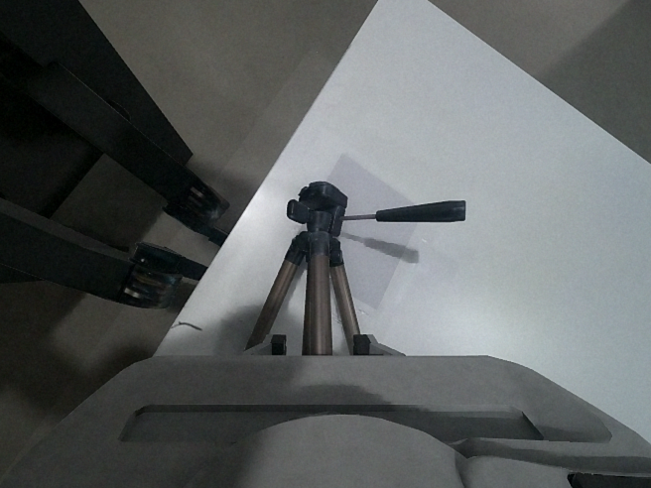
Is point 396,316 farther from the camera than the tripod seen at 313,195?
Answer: Yes.
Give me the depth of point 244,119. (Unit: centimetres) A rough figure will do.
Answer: Roughly 106 cm from the viewpoint.
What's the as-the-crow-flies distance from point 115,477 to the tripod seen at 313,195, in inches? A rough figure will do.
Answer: About 10 in, straight-line.
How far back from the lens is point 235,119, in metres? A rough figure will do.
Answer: That's 1.05 m.
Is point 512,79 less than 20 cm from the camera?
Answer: No.
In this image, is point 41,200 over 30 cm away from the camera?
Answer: Yes.
